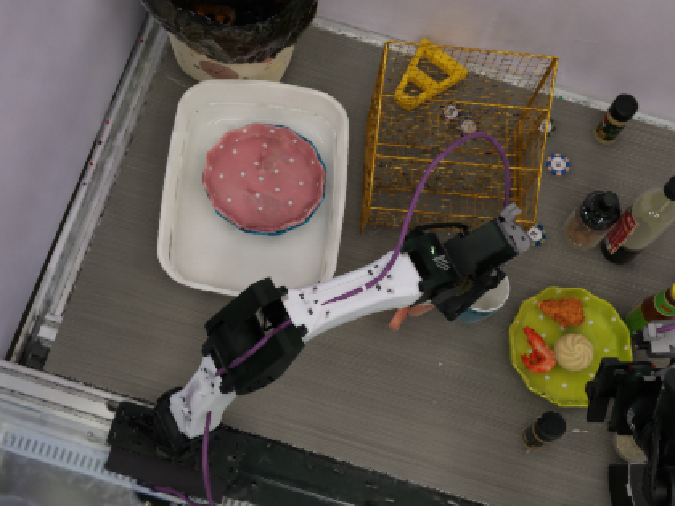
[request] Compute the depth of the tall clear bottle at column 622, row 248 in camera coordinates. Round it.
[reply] 1.7 m.
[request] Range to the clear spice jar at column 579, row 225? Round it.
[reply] 1.7 m.
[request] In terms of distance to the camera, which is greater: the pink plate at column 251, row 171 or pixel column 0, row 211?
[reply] The pink plate at column 251, row 171.
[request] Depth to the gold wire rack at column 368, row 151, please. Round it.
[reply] 1.7 m.
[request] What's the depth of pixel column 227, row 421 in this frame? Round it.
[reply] 1.6 m.
